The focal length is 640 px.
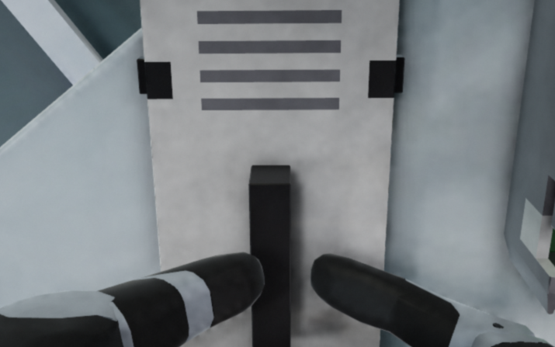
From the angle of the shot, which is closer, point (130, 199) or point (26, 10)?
point (130, 199)

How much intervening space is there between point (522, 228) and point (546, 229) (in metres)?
0.011

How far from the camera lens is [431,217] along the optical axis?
0.179m

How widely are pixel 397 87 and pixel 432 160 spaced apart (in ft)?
0.080

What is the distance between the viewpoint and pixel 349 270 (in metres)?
0.130

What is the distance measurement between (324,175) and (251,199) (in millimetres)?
22

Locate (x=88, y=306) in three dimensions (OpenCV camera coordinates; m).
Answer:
(-0.031, 0.021, 0.104)

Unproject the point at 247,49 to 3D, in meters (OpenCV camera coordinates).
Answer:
(-0.007, -0.030, 0.154)

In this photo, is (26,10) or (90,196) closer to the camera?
(90,196)

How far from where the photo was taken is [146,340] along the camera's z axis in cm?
10.6

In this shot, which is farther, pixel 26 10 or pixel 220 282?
pixel 26 10

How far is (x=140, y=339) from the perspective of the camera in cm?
10.5

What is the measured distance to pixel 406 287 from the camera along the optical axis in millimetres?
124

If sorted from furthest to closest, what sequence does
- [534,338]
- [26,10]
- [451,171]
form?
[26,10] > [451,171] > [534,338]

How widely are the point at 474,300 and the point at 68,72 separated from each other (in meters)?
0.839

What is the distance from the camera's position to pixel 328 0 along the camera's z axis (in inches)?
5.89

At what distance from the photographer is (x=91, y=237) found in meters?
0.182

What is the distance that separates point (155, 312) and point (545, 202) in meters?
0.095

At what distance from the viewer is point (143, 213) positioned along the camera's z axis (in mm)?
179

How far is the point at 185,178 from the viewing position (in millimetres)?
165

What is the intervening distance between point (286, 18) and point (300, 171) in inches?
1.52

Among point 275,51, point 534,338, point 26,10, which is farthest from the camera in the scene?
point 26,10

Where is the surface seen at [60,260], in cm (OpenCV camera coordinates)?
(-6.2, 2.5, 18.5)
